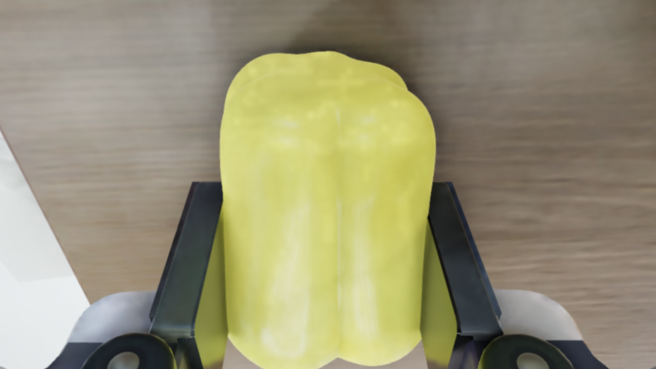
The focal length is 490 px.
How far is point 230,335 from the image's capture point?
94 mm

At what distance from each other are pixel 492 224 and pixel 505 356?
0.242 ft

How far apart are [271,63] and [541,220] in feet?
0.283

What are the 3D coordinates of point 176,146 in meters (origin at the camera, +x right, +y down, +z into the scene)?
(-0.037, -0.009, 0.116)

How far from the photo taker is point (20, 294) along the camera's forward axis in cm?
122.1

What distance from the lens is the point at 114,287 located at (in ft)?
0.482

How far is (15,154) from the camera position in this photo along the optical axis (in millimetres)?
117

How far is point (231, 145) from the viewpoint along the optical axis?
7.9 cm

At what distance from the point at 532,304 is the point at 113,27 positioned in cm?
9.4

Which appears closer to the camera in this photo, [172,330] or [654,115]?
[172,330]

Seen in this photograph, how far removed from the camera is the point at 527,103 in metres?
0.111

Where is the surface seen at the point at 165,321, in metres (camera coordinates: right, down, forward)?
(-0.024, 0.020, 0.070)

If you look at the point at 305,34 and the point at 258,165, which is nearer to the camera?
the point at 258,165

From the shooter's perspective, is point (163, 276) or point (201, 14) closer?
point (163, 276)

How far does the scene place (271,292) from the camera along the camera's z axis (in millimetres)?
85

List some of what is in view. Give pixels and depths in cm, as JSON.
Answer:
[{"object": "yellow bell pepper", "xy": [333, 130], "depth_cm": 7.7}]

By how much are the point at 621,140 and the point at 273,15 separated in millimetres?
86

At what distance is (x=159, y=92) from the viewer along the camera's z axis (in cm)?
10.8
